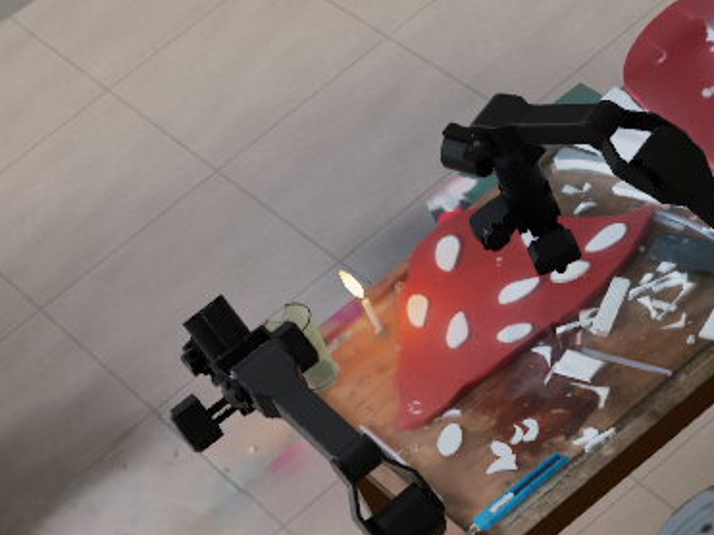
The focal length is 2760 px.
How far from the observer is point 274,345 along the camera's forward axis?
3070 mm

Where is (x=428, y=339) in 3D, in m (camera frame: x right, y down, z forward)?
(0.094, 0.095, 3.655)

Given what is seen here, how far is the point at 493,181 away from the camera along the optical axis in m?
3.98

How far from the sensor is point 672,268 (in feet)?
11.83

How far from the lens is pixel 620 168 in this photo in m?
3.30

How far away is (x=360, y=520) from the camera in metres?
2.93

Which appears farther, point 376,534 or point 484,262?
point 484,262

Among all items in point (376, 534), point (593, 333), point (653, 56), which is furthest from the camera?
point (653, 56)

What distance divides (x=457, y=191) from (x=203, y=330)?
916 millimetres

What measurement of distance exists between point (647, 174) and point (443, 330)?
48.4 cm

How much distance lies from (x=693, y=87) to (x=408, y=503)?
1017 mm

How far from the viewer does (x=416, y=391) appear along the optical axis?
3599mm

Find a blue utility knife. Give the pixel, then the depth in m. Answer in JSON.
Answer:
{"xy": [541, 470], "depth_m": 3.434}

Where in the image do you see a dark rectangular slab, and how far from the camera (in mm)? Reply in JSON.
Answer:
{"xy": [689, 247], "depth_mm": 3615}

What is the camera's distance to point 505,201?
3553 mm

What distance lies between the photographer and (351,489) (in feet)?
9.66

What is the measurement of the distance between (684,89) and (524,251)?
0.31 meters

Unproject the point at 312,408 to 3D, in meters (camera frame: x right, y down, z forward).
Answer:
(-0.048, 0.154, 3.003)

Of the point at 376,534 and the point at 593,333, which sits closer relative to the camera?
the point at 376,534
